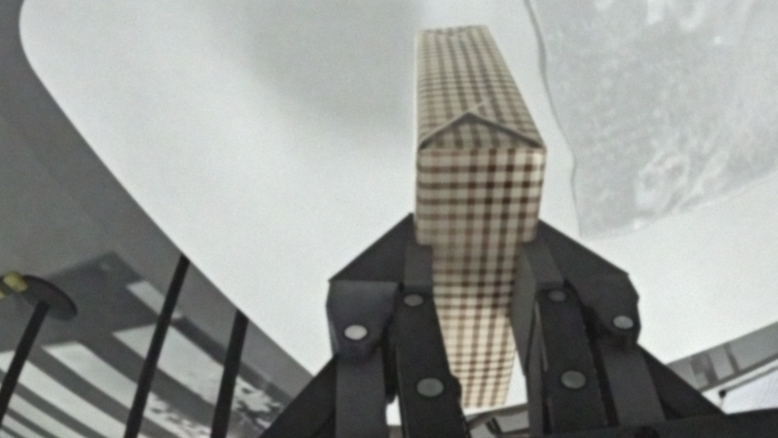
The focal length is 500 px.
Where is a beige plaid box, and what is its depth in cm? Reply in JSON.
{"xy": [454, 143], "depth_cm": 10.6}
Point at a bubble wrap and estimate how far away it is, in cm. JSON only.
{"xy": [654, 57], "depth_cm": 24.8}
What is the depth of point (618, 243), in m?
0.357
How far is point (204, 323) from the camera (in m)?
1.798
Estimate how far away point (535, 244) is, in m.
0.116
